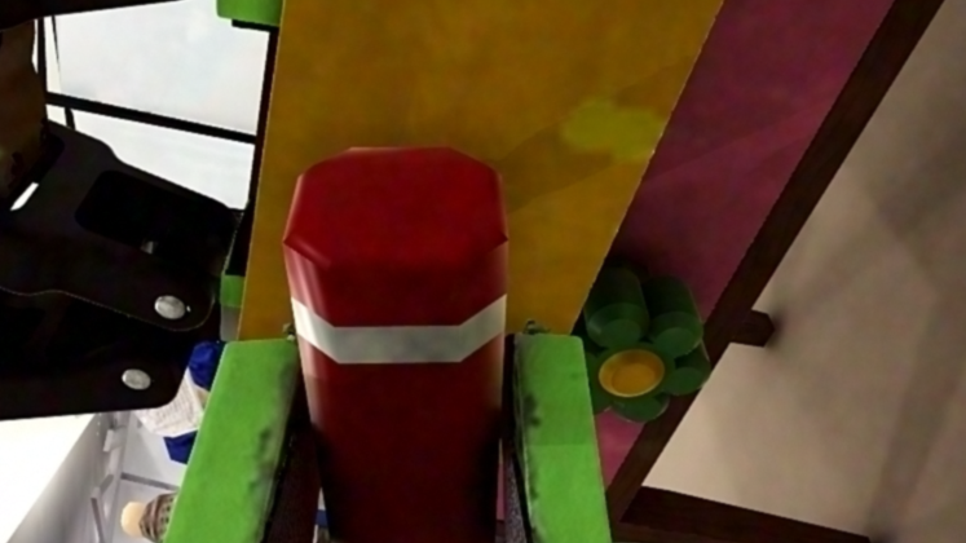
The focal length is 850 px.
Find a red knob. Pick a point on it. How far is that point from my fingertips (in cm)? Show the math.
Where the fingertips would meet: pixel (419, 399), depth ≈ 9.7 cm
Red knob: pixel (376, 235), depth ≈ 6.5 cm
Ahead = object depth - fingertip depth = 6.5 - 9.7 = -3.2 cm
Right of the fingertips ≈ -0.2 cm
Down from the fingertips ≈ -1.6 cm
Straight-line distance = sqrt(ahead^2 + right^2 + down^2) = sqrt((-3.2)^2 + (-0.2)^2 + (-1.6)^2) = 3.6 cm
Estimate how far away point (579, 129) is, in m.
0.114
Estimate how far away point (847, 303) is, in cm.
35.5
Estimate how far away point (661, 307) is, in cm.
18.9
